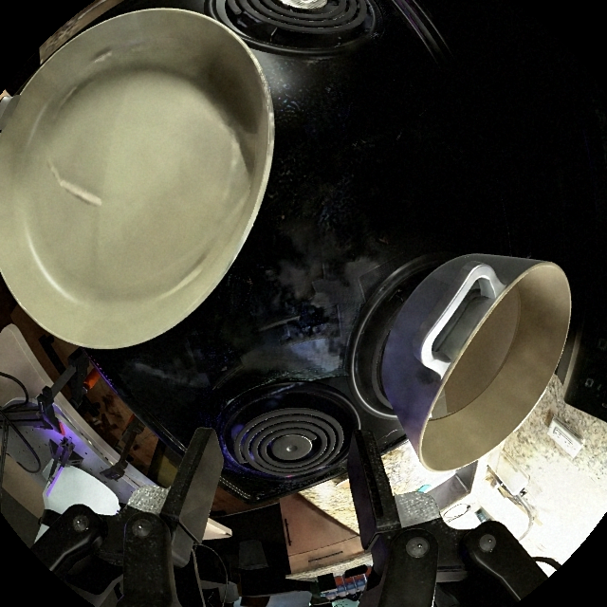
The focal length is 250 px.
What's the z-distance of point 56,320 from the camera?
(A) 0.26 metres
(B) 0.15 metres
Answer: B
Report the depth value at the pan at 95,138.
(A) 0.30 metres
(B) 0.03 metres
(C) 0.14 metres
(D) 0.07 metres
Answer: C
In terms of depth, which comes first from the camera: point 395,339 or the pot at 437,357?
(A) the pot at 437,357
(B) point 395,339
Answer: A
